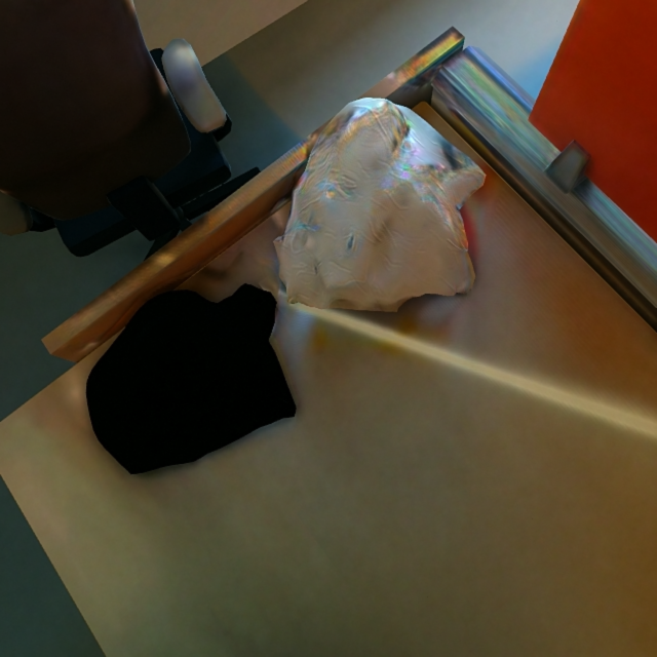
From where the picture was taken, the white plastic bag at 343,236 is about 0.81 m away.
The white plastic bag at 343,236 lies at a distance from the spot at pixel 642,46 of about 0.41 m.
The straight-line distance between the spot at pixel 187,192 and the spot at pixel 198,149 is 0.10 m.
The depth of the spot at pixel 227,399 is 0.83 m.
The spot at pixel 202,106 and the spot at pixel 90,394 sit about 0.59 m from each other.
